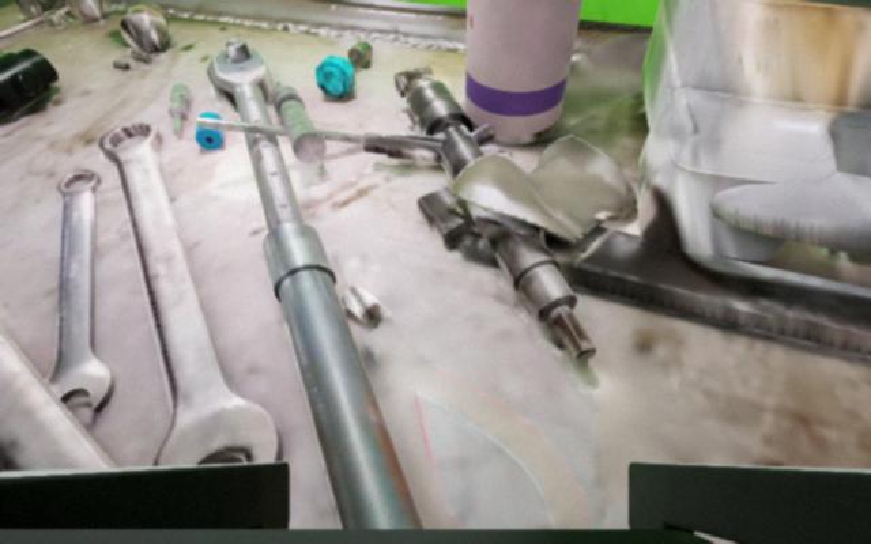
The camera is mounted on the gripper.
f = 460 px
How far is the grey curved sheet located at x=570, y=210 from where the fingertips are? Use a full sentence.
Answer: Measured from the fingertips, the grey curved sheet located at x=570, y=210 is 172 millimeters away.
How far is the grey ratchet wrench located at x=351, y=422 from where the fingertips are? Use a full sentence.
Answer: Measured from the fingertips, the grey ratchet wrench located at x=351, y=422 is 73 millimeters away.
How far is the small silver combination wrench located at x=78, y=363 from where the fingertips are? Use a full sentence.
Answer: Measured from the fingertips, the small silver combination wrench located at x=78, y=363 is 200 millimeters away.
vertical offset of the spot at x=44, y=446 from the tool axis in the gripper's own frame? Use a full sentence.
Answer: In the end effector's frame, the vertical correction needed to align with the spot at x=44, y=446 is 19 millimeters down.
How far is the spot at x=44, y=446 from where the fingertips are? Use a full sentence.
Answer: Measured from the fingertips, the spot at x=44, y=446 is 173 millimeters away.
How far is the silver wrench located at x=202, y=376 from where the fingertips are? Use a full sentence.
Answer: Measured from the fingertips, the silver wrench located at x=202, y=376 is 145 millimeters away.
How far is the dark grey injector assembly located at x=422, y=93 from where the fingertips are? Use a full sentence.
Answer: Measured from the fingertips, the dark grey injector assembly located at x=422, y=93 is 248 millimeters away.
